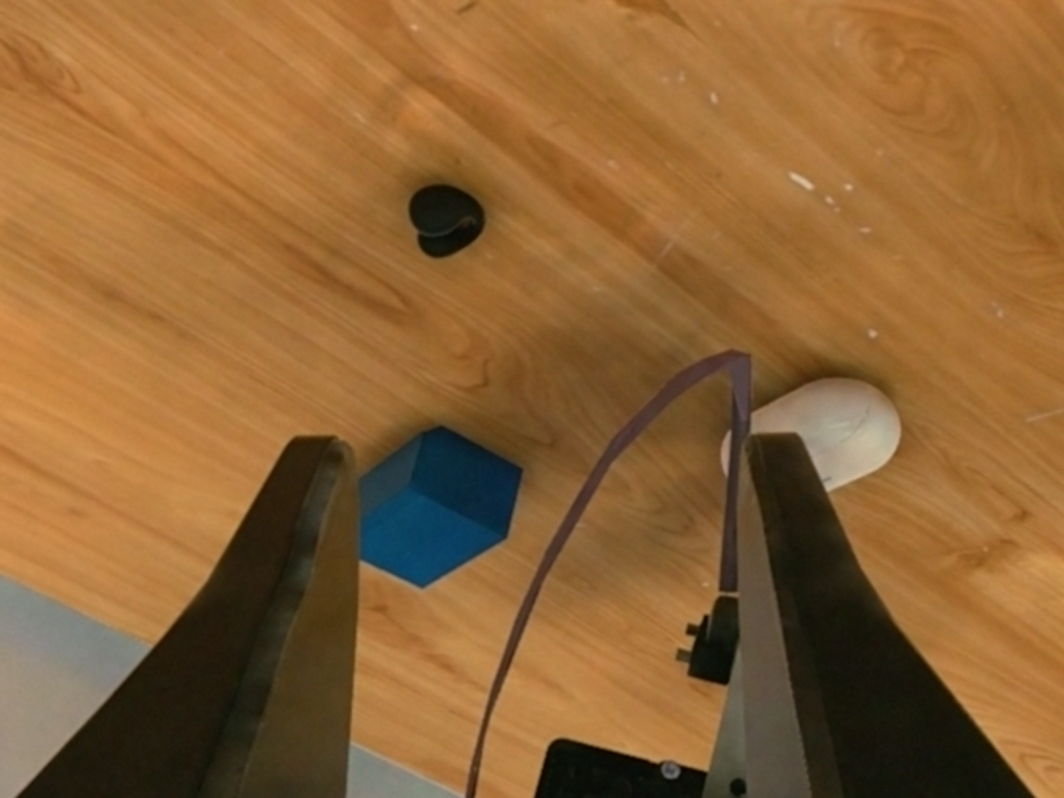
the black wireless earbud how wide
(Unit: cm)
2.0

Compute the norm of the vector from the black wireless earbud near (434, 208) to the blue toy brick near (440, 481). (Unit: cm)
13.6

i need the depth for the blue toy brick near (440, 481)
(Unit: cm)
51.4

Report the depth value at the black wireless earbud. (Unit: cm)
41.3

